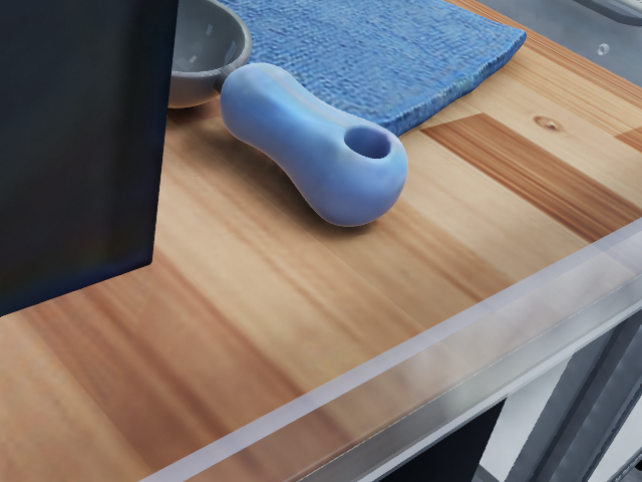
whats closer to the camera pixel [344, 86] or the grey scoop at [300, 131]
the grey scoop at [300, 131]

Can you tell how far pixel [442, 5] is from the camera? A rough figure will do.
29 centimetres

Depth check: which is nearer the camera, pixel [20, 460] or pixel [378, 270]?
pixel [20, 460]

Estimate depth: pixel [237, 312]. A rough figure will do.
15 centimetres

Pixel [498, 140] or pixel [190, 136]: which one is nearer the camera?
pixel [190, 136]

Next, the distance between pixel [498, 140] and pixel [344, 86]. A rough figure will do.
5 centimetres

